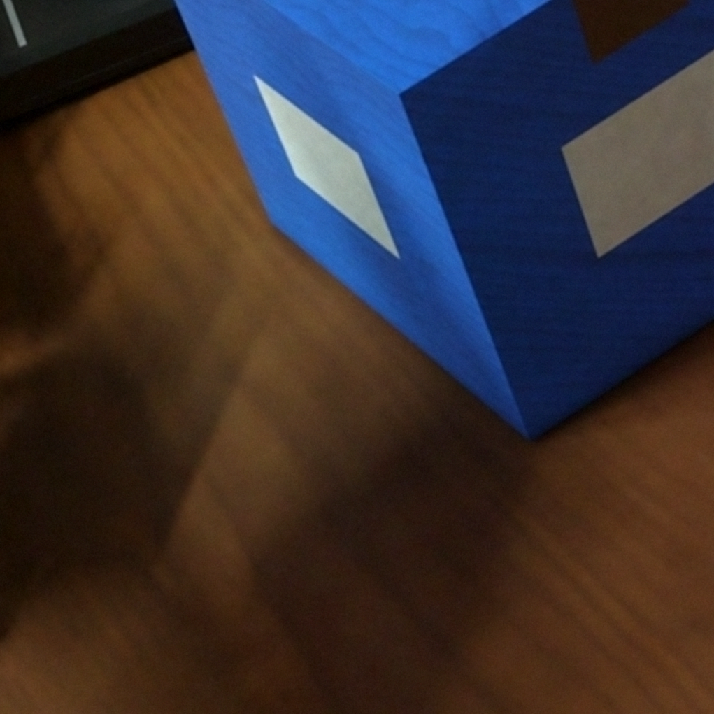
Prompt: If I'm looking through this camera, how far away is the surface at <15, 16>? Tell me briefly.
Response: That's 87.3 centimetres.

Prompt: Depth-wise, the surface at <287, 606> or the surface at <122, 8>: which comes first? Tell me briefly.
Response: The surface at <287, 606>, it seems.

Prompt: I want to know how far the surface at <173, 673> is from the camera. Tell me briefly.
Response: Somewhere near 63.3 centimetres.

